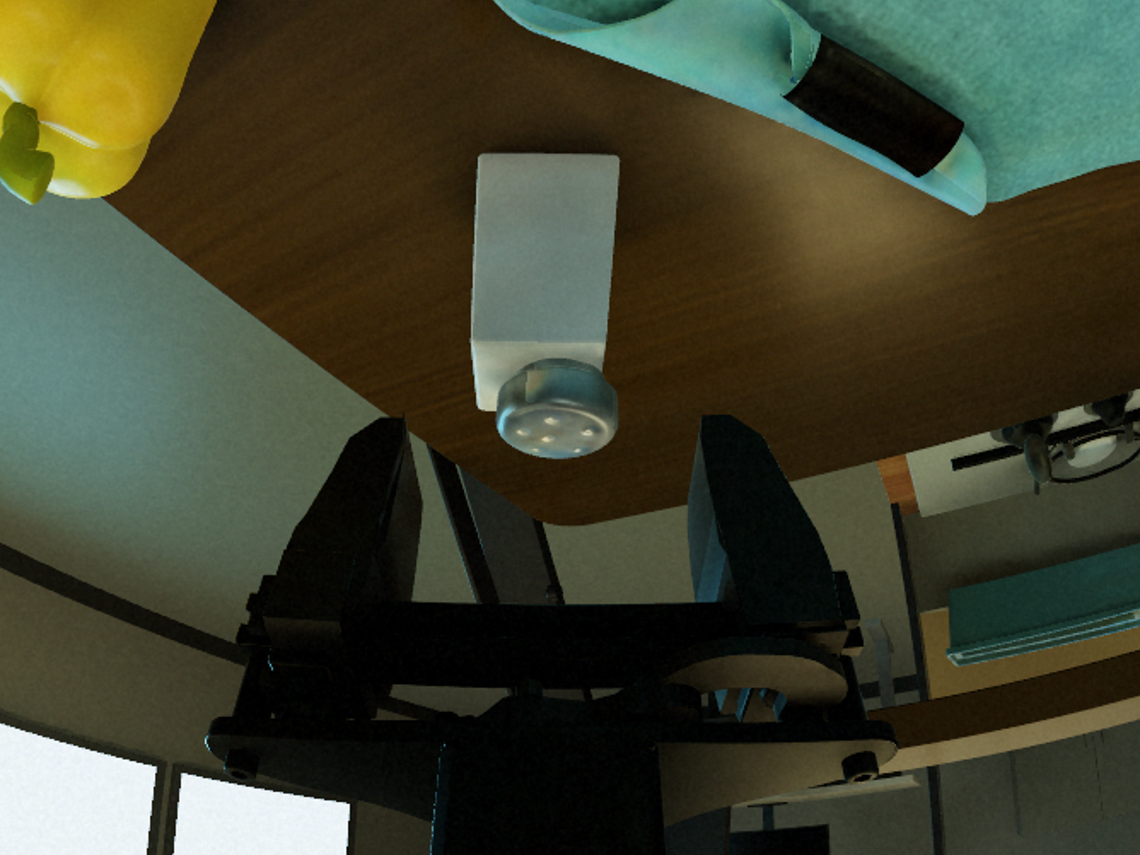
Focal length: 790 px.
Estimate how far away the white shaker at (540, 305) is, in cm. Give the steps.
Real size ≈ 2.9 cm
Opposite edges: (471, 305), (608, 306)
Apparent size = √((608 - 471)² + (306 - 305)²) = 137 px
Depth = focal length × real size / apparent size = 790 × 2.9 / 137 = 16.7 cm
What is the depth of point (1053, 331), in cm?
24.3
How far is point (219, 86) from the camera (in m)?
0.168
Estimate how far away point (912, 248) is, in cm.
21.3
